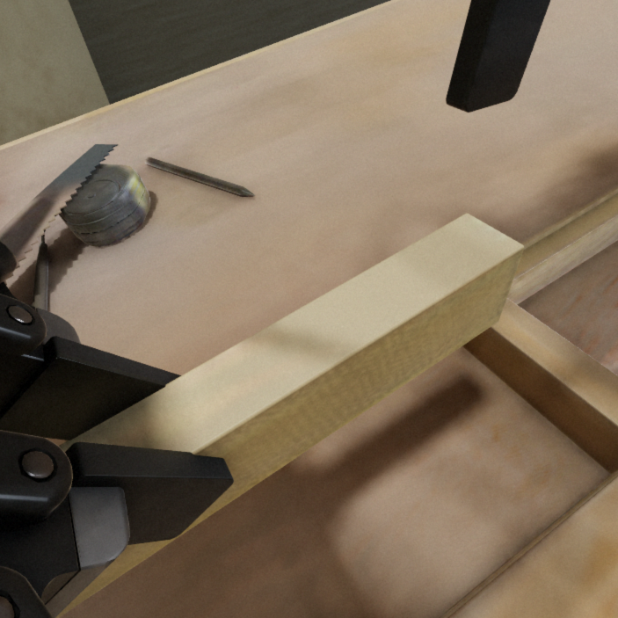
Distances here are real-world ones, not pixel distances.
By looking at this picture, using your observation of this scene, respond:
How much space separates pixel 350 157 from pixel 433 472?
251mm

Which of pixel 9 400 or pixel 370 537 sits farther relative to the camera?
pixel 370 537

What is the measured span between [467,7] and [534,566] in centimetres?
63.6

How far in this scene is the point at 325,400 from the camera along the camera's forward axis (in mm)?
101

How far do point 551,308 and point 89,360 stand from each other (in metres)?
0.274

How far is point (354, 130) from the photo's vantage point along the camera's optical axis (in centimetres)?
36.2

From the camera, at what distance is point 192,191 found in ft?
1.101

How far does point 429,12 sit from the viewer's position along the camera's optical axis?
0.535 m

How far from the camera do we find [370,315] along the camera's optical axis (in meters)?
0.101

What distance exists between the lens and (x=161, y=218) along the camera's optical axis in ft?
1.037

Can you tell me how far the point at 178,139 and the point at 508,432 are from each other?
39.0 centimetres

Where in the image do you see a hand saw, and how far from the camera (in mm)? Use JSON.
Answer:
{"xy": [54, 193], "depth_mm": 296}

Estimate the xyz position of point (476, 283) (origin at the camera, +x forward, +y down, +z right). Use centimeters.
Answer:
(10.7, -0.7, 4.5)

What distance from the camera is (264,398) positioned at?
90mm

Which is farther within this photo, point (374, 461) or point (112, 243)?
point (112, 243)

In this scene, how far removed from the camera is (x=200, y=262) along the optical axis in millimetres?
275

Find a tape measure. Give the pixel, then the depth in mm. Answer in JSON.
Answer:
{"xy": [101, 211], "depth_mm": 282}

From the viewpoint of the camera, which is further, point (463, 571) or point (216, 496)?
point (463, 571)

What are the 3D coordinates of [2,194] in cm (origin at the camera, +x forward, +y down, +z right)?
(38.0, -11.2, -30.2)

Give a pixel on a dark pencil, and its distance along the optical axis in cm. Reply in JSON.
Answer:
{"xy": [234, 188], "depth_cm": 31.7}
